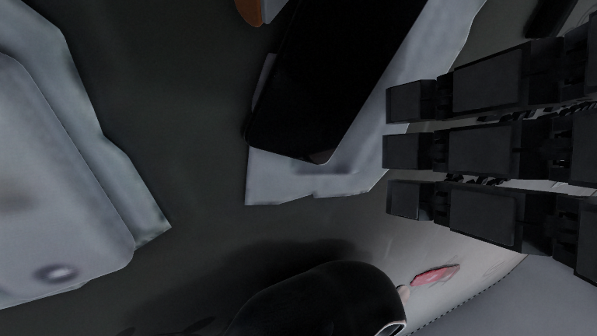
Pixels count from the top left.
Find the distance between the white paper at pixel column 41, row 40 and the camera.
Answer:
Roughly 10.0 cm.
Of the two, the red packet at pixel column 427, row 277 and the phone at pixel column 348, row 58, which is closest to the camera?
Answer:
The phone.
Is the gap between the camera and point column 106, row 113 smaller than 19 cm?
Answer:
Yes.
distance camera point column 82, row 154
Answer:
Roughly 13.2 cm.
